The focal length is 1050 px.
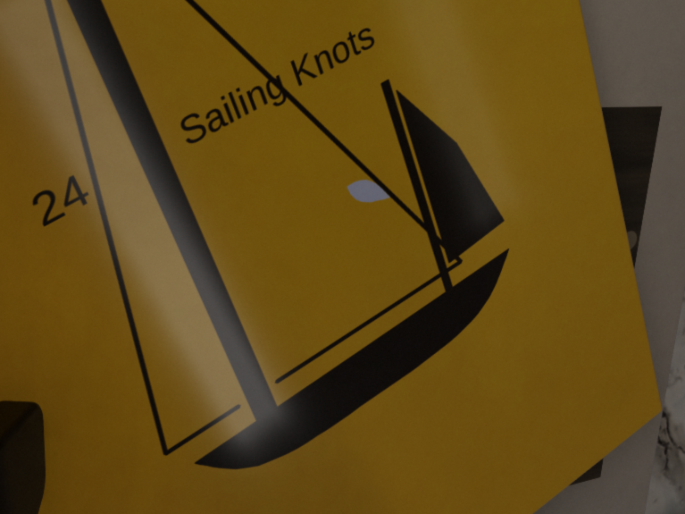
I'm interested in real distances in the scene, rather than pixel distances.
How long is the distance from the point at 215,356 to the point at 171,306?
13 millimetres

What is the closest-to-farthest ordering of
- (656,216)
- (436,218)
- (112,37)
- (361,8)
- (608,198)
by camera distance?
(112,37)
(361,8)
(436,218)
(608,198)
(656,216)

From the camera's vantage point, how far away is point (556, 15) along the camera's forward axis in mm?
200

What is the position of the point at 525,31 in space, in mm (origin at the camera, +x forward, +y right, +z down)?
(197, 34, -42)

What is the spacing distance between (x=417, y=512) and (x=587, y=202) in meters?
0.073

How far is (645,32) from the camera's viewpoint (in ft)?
0.761

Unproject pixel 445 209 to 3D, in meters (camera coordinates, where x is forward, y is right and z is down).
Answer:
(0.199, 0.019, -0.009)

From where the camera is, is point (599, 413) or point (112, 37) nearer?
point (112, 37)

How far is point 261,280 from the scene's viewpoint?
181 mm

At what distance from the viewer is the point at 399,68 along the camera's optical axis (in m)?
0.184

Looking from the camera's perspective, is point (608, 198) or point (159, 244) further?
point (608, 198)

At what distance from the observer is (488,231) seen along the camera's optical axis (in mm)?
206

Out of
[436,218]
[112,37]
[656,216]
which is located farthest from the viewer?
[656,216]

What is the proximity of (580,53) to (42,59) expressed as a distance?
0.106 metres

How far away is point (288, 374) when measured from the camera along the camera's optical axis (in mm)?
189

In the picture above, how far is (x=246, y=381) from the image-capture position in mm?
185

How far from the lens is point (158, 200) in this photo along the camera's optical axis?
0.167 meters

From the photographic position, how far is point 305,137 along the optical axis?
0.178 m

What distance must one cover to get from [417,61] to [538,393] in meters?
0.081

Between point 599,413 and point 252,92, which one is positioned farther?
point 599,413

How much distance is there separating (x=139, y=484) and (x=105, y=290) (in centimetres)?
3.6

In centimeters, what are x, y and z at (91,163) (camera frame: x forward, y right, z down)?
(15.9, -3.8, -1.4)

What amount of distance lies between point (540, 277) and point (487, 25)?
5.5cm
